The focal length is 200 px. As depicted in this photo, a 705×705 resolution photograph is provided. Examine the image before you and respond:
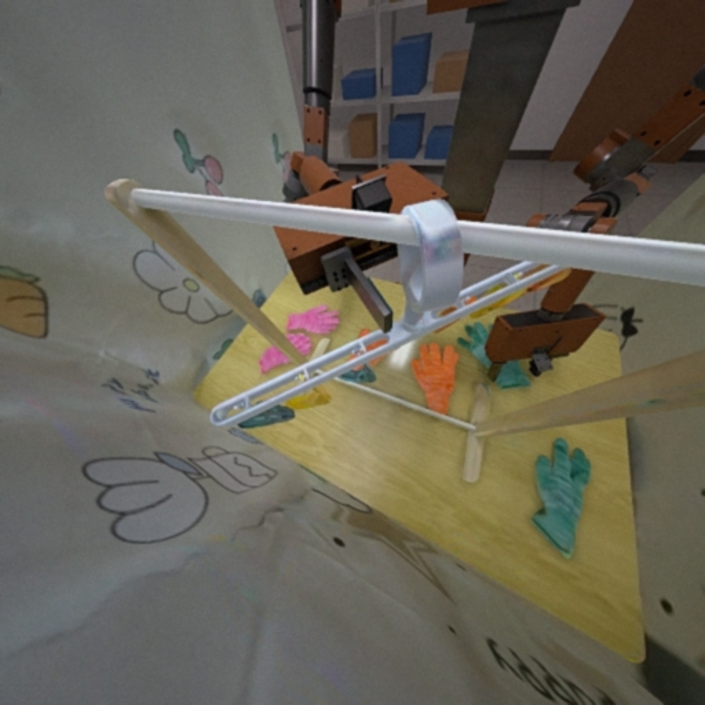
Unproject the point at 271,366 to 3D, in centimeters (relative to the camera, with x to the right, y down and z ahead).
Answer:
(-23.2, 4.2, 59.0)

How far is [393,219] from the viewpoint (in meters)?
0.108

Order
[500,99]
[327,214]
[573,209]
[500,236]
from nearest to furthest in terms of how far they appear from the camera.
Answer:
[500,236]
[327,214]
[573,209]
[500,99]

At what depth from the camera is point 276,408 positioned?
0.211 metres

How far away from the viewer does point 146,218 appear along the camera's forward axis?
18.6 centimetres

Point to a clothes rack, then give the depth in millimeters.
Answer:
[340, 223], 118 millimeters

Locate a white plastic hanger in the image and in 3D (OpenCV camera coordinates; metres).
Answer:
(439, 247), at (0.040, -0.048, 0.093)

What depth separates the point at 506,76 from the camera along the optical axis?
0.355m

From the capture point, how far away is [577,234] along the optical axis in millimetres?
86

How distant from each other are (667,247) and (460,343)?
0.503 metres

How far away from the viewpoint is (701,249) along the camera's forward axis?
2.95 inches

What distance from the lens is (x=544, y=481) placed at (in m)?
0.392

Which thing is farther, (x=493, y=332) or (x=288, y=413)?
(x=493, y=332)

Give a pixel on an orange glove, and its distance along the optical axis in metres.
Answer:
(442, 383), 0.501 metres

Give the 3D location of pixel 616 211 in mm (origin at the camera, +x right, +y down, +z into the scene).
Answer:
(418, -224, 325)

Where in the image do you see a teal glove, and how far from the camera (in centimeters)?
[556,522], 36.1 centimeters

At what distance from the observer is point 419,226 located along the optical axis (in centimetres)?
9.5

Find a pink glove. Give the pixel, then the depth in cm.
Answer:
[316, 325], 63.4 cm

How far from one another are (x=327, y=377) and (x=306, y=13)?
0.705m

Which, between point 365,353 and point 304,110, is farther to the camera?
point 304,110

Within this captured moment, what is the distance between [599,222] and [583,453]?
0.415 m

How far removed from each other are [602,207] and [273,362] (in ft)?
2.339
